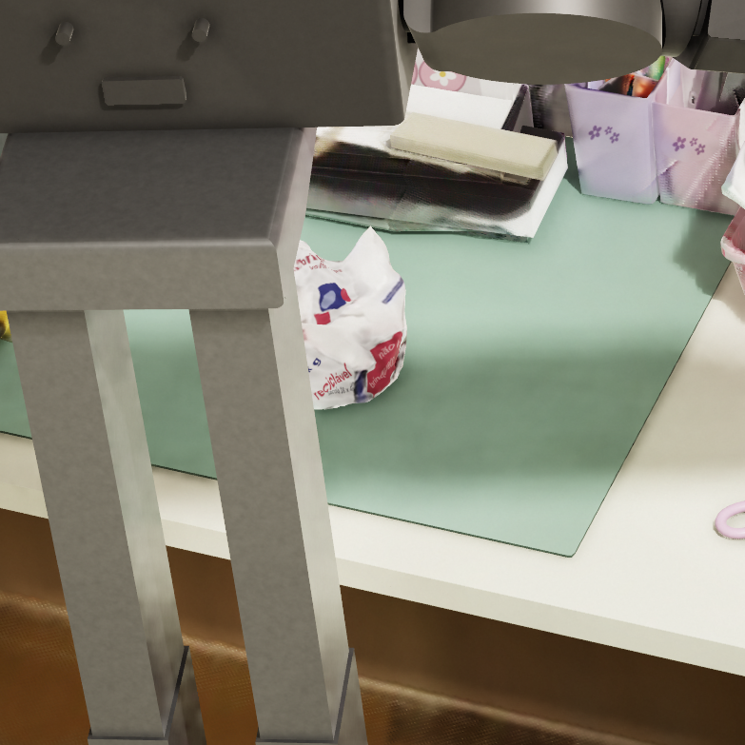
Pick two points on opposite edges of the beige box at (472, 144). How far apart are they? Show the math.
True size ≈ 12.4 cm
Opposite edges: (394, 129), (554, 161)
Size in the image = √((554 - 394)² + (161 - 129)²) = 163 px
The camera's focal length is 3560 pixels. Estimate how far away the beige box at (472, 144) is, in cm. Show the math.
Depth = focal length × true size / size in the image = 3560 × 12.4 / 163 = 270.8 cm
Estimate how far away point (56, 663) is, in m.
2.609
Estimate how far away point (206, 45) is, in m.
1.786
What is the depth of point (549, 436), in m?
2.407
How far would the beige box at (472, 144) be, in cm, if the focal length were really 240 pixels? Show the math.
Depth = focal length × true size / size in the image = 240 × 12.4 / 163 = 18.3 cm
